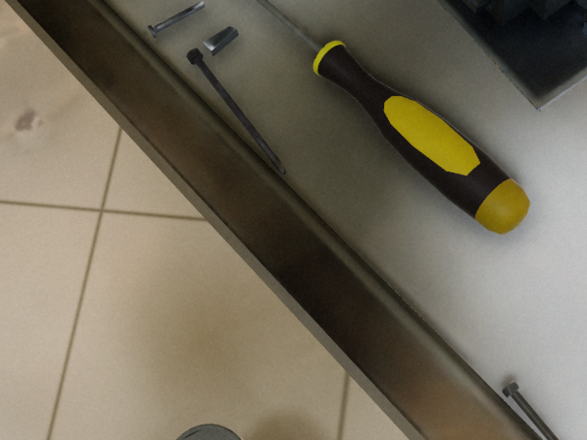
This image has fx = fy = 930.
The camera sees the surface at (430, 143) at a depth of 291 millimeters.
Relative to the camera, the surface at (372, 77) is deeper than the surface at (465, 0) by 48 millimeters.
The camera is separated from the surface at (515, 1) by 264 millimeters.
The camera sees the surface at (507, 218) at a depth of 281 millimeters.
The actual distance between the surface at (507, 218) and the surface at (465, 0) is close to 67 millimeters.
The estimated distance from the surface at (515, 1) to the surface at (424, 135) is 51 millimeters.
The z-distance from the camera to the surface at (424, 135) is 292 millimeters.
